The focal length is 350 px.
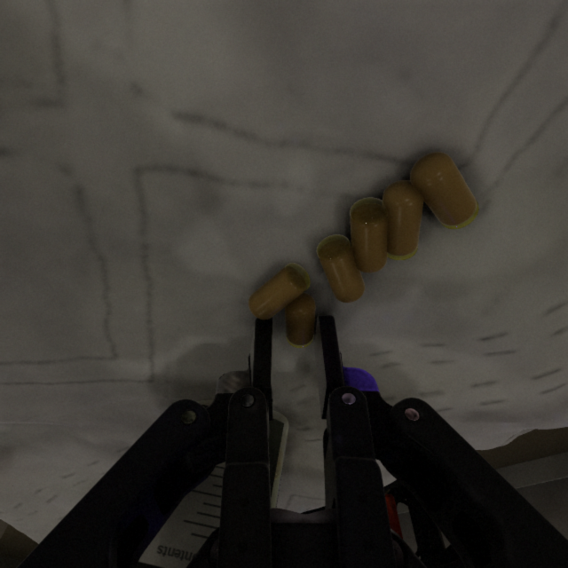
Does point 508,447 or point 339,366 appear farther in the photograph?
point 508,447

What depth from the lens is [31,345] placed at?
0.502 feet

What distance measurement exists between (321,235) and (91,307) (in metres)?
0.102

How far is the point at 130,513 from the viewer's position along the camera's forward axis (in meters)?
0.087

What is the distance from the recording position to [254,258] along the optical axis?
13.2cm

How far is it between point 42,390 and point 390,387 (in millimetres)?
178

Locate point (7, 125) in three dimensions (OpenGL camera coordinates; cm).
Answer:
(-7.2, 4.2, -9.1)

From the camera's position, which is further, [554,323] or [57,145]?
[554,323]

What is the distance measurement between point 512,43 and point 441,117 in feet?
0.067

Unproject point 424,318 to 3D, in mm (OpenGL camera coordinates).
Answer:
(58, -14, -145)

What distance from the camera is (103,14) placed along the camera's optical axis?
82 mm

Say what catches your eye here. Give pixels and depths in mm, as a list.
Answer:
- capsule (296,330): 140 mm

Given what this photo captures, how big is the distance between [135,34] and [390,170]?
0.077 metres

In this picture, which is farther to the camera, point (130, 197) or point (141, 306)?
point (141, 306)

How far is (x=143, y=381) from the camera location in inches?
7.06

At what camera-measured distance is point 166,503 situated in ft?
0.348

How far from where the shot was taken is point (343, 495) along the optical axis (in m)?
0.084

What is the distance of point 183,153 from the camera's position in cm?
10.0
